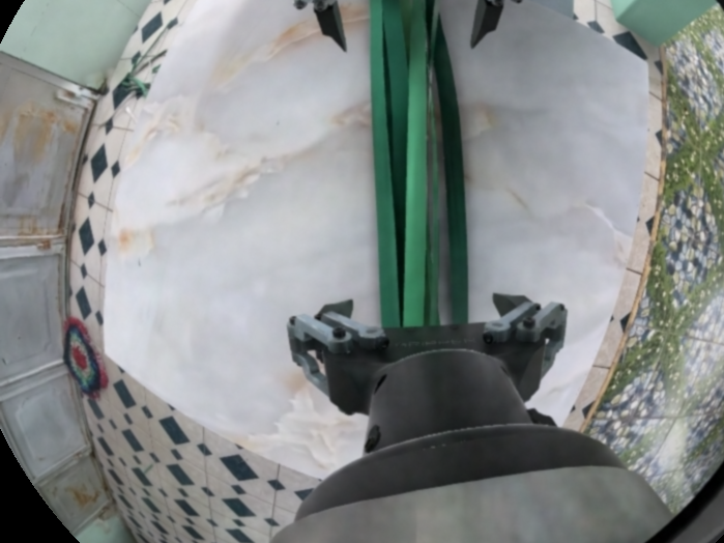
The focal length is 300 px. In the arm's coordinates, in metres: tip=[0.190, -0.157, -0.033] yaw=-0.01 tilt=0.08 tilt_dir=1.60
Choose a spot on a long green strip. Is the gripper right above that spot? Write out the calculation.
Long green strip: pixel (375, 23)
Going straight down, the gripper lands at: (422, 293)
Offset right in the picture ≈ -0.030 m
Offset up in the picture ≈ 0.251 m
Picture right, in the arm's axes = (cos(yaw), sin(yaw)) = (cos(-0.01), sin(-0.01)) = (1.000, -0.010)
Picture up, in the arm's axes = (-sin(yaw), cos(yaw)) = (0.010, 1.000)
Move = offset right · picture right + offset up · picture up = -0.030 · (1.000, -0.010) + 0.251 · (0.010, 1.000) = (-0.027, 0.251) m
Target = tip + move = (0.190, -0.157) + (-0.027, 0.251) = (0.163, 0.094) m
Length of the move = √((-0.027)² + 0.251²) = 0.252 m
Lined up (within 0.02 m)? 0.252 ≥ 0.02, so no
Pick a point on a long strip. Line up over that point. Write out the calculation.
Long strip: pixel (446, 108)
Going straight down, the gripper lands at: (422, 293)
Offset right in the picture ≈ 0.029 m
Offset up in the picture ≈ 0.155 m
Picture right, in the arm's axes = (cos(yaw), sin(yaw)) = (cos(-0.01), sin(-0.01)) = (1.000, -0.010)
Picture up, in the arm's axes = (-sin(yaw), cos(yaw)) = (0.010, 1.000)
Move = offset right · picture right + offset up · picture up = 0.029 · (1.000, -0.010) + 0.155 · (0.010, 1.000) = (0.031, 0.155) m
Target = tip + move = (0.190, -0.157) + (0.031, 0.155) = (0.221, -0.002) m
Length of the move = √(0.031² + 0.155²) = 0.158 m
Already lined up (within 0.02 m)? 0.158 ≥ 0.02, so no
